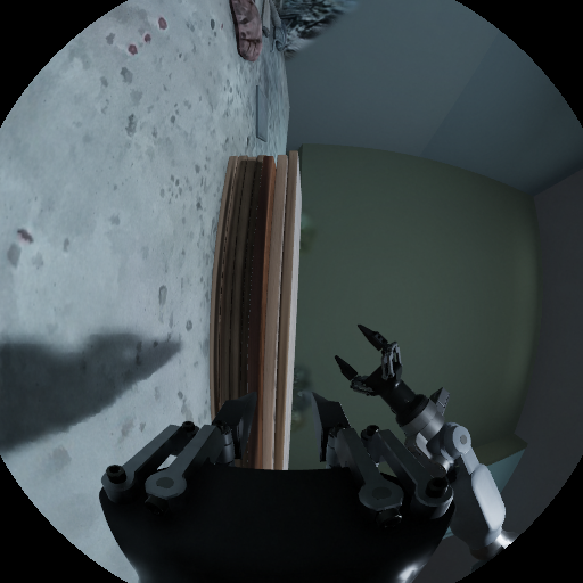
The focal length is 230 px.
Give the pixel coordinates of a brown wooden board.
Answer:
(280,412)

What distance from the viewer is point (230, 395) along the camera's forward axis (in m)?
0.28

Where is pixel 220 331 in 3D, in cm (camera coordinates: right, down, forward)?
(-9.1, 5.2, 28.2)

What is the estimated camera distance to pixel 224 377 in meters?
0.28

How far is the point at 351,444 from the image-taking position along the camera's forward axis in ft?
0.20

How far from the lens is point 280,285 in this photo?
11.86 inches

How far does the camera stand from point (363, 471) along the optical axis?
0.150 ft

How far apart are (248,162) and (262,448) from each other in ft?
1.34

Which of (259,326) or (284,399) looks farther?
(284,399)

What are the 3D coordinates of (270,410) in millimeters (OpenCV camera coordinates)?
(-27, 155, 272)

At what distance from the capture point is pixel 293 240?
302 mm

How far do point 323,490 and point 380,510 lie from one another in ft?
0.06

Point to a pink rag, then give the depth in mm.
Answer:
[251, 34], 206 mm

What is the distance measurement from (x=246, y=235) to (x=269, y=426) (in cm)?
25.6

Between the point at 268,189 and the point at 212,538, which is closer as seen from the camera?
the point at 212,538

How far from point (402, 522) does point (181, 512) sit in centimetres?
5.2

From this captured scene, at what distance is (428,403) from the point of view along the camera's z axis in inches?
12.18

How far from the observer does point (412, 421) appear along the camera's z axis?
30.0 cm

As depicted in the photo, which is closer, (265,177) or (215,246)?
(265,177)
